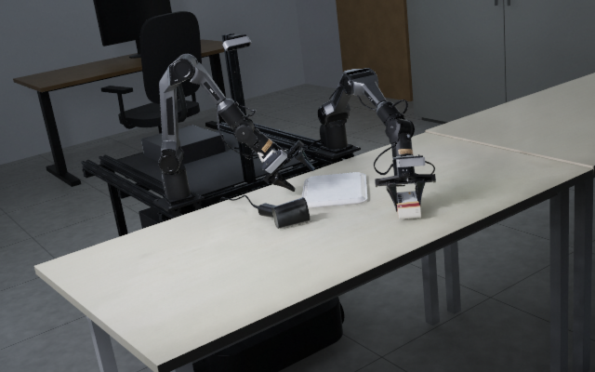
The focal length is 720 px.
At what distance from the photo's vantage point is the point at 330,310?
2.640 meters

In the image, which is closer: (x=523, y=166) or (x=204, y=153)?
(x=523, y=166)

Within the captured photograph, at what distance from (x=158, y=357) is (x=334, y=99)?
119.6cm

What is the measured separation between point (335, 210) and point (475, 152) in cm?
61.9

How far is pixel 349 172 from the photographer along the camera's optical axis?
7.713ft

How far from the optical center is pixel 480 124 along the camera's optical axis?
2663mm

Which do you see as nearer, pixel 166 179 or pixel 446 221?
pixel 446 221

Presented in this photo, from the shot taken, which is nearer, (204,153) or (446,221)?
(446,221)

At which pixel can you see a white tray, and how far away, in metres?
(336, 191), 2.160 metres

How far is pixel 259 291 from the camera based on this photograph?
1643 mm

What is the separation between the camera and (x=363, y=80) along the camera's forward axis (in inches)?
84.34

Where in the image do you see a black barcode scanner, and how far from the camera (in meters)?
(279, 214), 1.953 meters

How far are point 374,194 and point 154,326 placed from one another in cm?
83.9

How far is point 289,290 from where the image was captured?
163.0 centimetres

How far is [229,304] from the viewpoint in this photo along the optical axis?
160.2cm

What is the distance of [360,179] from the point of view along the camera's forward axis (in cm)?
223.6

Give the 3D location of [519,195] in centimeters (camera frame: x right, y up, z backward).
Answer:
(61.4, -2.7, -199.3)

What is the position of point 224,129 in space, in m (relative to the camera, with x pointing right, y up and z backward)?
(-0.311, 0.240, -3.068)

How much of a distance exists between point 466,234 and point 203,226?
2.408 ft
